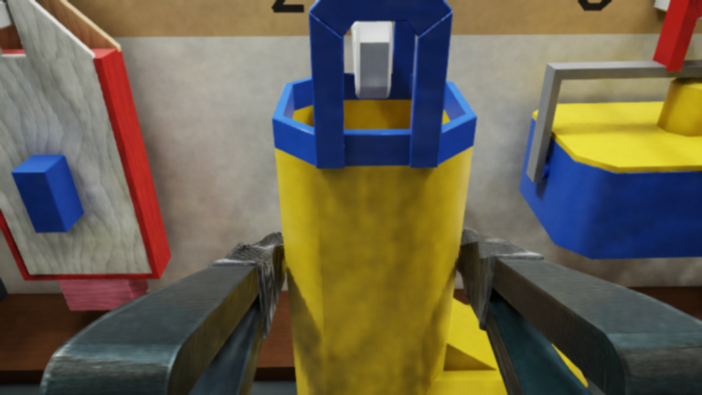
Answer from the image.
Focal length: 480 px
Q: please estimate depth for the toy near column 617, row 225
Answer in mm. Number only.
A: 202
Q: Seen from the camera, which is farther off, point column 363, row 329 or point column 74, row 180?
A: point column 74, row 180
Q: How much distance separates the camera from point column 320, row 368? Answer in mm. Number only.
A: 146
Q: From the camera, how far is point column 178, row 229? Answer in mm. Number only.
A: 296
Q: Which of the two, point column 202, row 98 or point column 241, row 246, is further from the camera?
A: point column 202, row 98
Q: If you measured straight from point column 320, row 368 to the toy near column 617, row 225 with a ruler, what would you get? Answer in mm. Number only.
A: 141
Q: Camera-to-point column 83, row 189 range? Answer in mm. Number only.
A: 239
